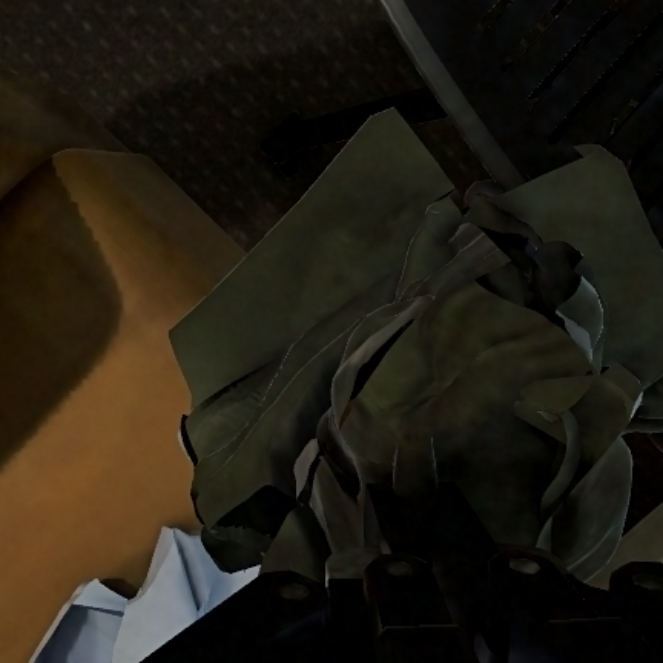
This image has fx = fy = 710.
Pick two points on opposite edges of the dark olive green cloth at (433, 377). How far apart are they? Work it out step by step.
Physical size ≈ 15.2 cm
Opposite edges: (273, 227), (615, 549)
Apparent size = sqrt((615 - 273)^2 + (549 - 227)^2) = 470 px
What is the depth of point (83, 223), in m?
0.465
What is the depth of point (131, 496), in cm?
49.6
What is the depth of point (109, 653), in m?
0.518
